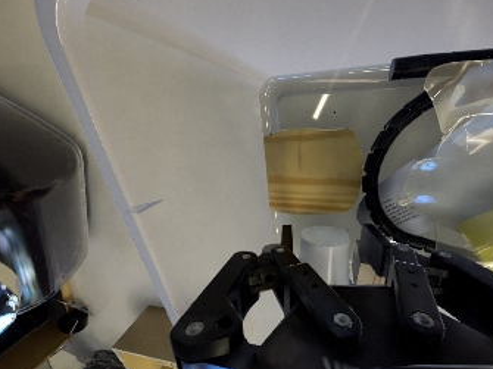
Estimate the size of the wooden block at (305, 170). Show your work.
Real span ≈ 6.9 cm
Edges: (266, 172), (363, 169)
Span in pixels = √((363 - 266)² + (172 - 169)²) = 97 px
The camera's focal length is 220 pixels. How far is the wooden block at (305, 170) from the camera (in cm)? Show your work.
Depth = focal length · real span / span in pixels = 220 · 6.9 / 97 = 15.6 cm
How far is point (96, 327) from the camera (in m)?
0.40
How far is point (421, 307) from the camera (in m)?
0.07
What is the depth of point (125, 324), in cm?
36.9
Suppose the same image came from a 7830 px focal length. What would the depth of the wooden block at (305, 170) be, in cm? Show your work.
Depth = focal length · real span / span in pixels = 7830 · 6.9 / 97 = 557.0 cm
